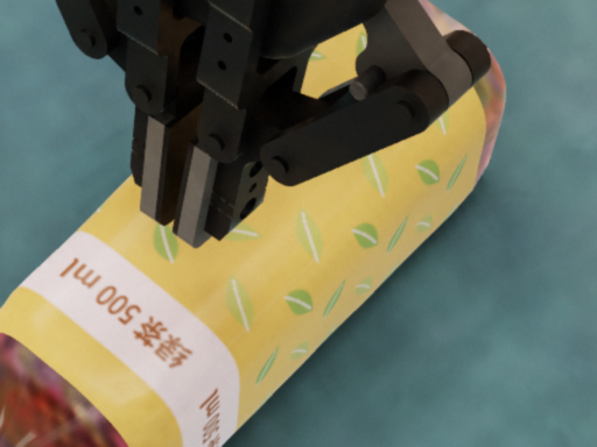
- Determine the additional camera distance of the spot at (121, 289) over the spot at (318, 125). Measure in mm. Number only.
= 87
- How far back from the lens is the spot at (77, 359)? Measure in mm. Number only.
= 591
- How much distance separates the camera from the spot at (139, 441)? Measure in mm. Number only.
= 589
